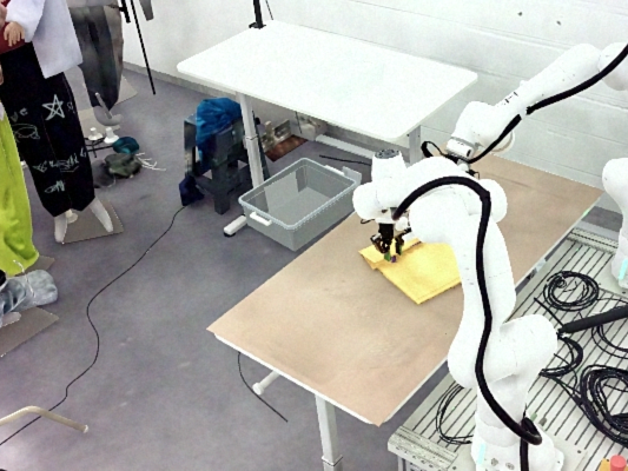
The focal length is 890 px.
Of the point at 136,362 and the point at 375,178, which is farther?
the point at 136,362

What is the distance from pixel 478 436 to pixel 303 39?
2.367 meters

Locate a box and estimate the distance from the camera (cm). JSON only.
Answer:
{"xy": [299, 192], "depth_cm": 459.7}

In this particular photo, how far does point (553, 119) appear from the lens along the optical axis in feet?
13.343

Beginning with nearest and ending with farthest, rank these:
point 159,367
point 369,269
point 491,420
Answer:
point 491,420 < point 369,269 < point 159,367

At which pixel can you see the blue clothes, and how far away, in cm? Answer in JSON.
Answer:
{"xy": [224, 115], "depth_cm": 428.9}

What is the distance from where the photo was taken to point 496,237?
73.57 inches

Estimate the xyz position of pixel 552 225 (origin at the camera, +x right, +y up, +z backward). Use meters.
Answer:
(0.725, 0.031, -2.687)

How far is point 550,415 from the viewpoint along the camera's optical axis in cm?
226.0

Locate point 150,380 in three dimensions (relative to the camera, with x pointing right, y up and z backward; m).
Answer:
(-0.661, -0.588, -3.604)

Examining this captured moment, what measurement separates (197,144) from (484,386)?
2.759m

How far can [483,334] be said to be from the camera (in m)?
1.880

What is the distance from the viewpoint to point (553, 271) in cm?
271.6

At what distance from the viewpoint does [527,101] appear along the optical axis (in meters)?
2.496

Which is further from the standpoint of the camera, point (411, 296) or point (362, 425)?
point (362, 425)

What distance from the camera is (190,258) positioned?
4238 millimetres

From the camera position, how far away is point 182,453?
129.19 inches

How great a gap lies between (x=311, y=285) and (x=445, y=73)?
1403 millimetres

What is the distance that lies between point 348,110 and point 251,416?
4.038 feet
